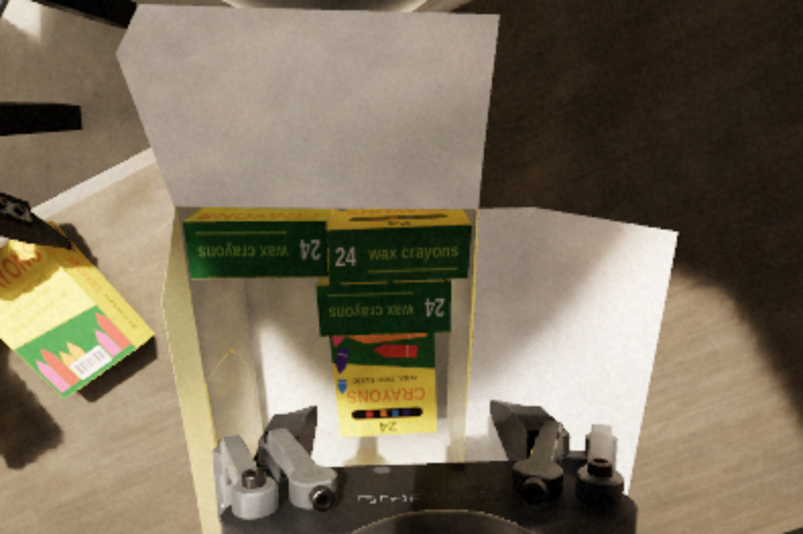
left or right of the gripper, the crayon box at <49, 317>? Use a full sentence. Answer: Relative to the gripper, the crayon box at <49, 317> is on the left.
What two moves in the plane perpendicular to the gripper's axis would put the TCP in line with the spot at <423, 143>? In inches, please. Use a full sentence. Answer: In the plane perpendicular to the gripper's axis, the tool must move to align with the spot at <423, 143> by 0.3 inches to the right and 4.4 inches up.
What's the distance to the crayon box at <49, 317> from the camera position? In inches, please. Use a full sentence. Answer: The distance from the camera to the crayon box at <49, 317> is 13.7 inches.
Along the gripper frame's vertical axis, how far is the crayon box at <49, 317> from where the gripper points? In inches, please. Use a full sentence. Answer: In gripper coordinates, the vertical delta from the gripper's pointing axis to the crayon box at <49, 317> is 0.9 inches up.
